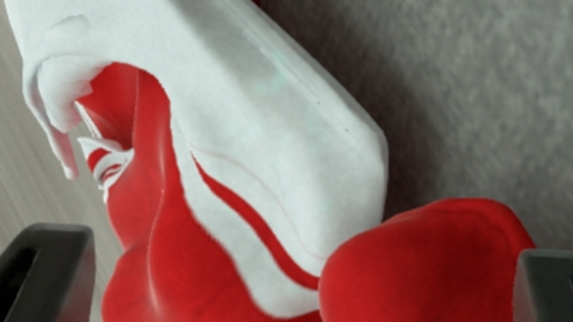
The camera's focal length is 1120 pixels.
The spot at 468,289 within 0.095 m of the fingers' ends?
yes
